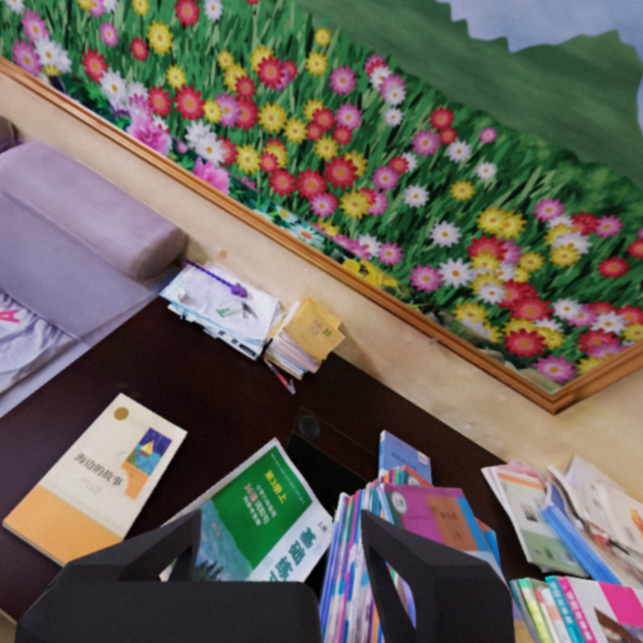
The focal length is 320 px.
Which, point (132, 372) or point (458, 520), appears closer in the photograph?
point (458, 520)

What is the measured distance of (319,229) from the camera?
878 millimetres

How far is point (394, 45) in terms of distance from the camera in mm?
579

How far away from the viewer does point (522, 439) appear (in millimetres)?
1197

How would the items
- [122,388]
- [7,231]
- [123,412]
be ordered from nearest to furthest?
[123,412] < [122,388] < [7,231]

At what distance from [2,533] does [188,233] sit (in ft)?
2.575

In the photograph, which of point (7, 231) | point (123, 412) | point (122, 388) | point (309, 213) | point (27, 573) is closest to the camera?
point (27, 573)

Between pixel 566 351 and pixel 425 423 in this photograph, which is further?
pixel 425 423

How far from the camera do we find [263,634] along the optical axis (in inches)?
3.45

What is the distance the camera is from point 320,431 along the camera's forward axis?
0.921 m

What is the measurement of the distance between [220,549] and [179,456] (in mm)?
180

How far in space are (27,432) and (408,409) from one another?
97.9 cm

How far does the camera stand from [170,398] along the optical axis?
750 millimetres

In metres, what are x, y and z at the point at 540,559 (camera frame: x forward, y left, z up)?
(0.991, -0.496, -0.517)

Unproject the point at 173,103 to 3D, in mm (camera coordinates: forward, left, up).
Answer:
(724, 417, 618)

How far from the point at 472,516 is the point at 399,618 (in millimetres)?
591

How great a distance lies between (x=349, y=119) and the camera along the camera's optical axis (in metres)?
0.684

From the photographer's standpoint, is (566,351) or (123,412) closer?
(123,412)

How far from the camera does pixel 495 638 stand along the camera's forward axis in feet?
0.362

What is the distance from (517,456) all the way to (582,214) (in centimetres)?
81.5

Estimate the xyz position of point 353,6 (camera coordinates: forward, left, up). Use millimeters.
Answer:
(544, -63, 669)

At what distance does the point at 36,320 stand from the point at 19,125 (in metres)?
0.684

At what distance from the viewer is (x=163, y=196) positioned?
92.0 centimetres
